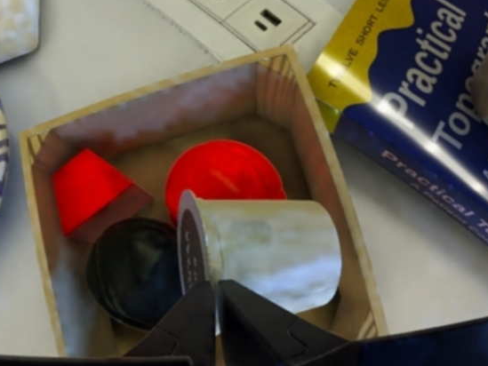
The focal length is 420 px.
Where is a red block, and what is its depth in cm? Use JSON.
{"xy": [92, 184], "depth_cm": 19.2}
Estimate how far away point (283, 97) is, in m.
0.184
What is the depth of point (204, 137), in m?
0.227
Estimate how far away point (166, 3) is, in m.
0.248
